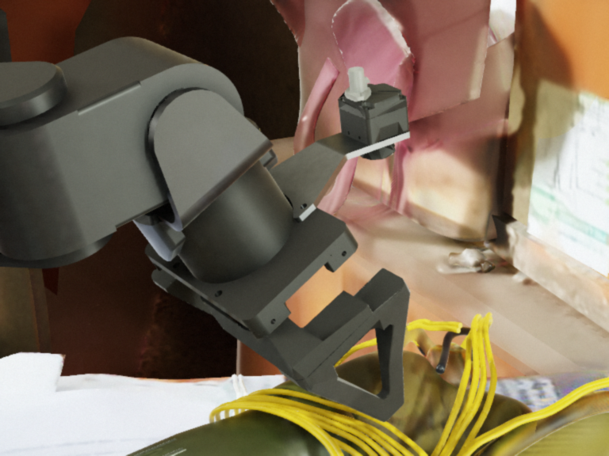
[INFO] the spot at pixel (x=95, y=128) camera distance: 55.8 cm.
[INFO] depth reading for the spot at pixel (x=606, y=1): 95.2 cm.
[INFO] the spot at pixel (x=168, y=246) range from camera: 61.4 cm.
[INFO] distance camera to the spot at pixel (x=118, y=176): 57.1 cm.
